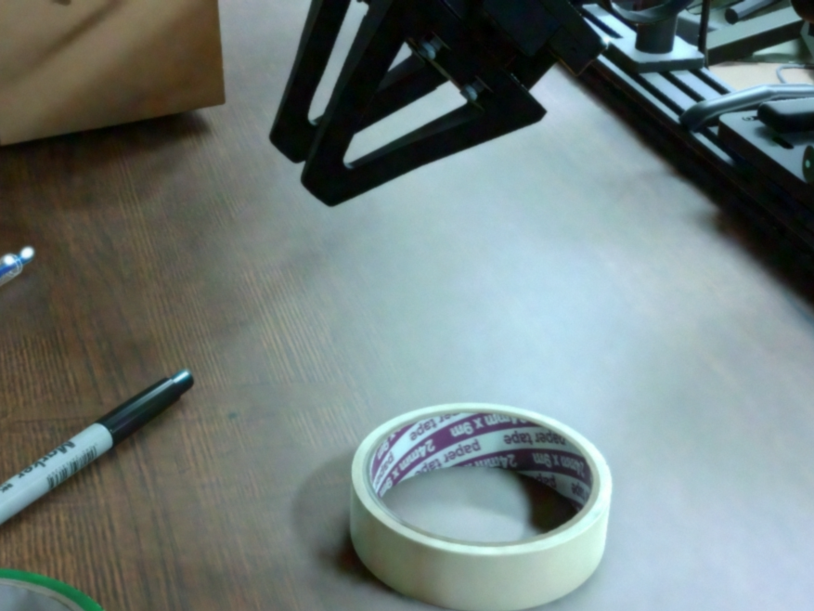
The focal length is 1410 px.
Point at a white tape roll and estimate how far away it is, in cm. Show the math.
Position in the image: (448, 437)
Edge pixels: (351, 505), (608, 510)
Apparent span = sqrt((608 - 351)**2 + (510 - 505)**2) = 257 px
Physical span ~ 8.6 cm
Depth = focal length * physical span / apparent span = 1410 * 8.6 / 257 = 47.2 cm
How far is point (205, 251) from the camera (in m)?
0.681
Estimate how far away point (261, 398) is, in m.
0.569
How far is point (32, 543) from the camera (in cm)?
48.6
